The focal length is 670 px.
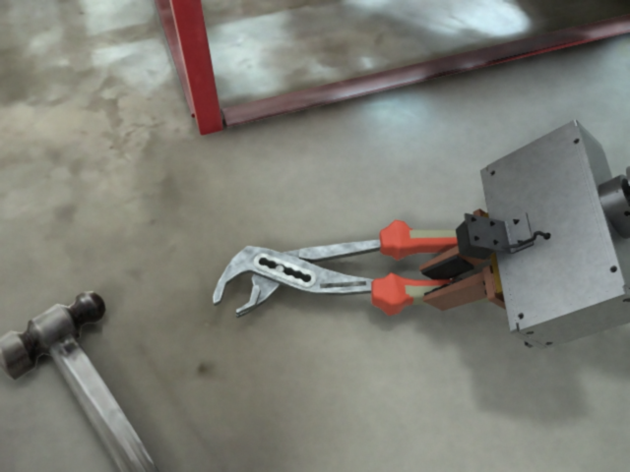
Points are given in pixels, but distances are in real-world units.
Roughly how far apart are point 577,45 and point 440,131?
22.0 cm

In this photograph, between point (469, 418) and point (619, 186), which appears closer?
point (619, 186)

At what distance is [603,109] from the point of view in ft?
2.36

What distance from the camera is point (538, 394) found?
53.5 centimetres

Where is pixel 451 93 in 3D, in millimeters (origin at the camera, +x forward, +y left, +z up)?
(735, -149, 156)

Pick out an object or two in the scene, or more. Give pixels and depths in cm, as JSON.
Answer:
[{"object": "red handled pliers", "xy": [312, 278], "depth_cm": 56.3}, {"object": "hammer", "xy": [63, 347], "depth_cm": 53.6}]

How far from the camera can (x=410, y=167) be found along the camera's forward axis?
0.67 m

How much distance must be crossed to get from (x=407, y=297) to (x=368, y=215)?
116 millimetres

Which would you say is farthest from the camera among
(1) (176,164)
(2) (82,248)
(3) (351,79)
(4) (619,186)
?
(3) (351,79)

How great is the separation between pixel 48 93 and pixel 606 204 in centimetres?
58.5

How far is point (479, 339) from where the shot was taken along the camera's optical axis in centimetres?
56.3

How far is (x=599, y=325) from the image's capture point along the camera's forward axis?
1.488 feet

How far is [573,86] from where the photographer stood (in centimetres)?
74.1

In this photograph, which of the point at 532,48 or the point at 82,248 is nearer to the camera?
the point at 82,248

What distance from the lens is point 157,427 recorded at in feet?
1.71

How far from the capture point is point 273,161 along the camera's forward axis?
0.68 meters

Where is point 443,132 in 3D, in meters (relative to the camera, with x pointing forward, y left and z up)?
(0.702, -0.134, 0.109)

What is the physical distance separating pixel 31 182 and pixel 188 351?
25.5 cm
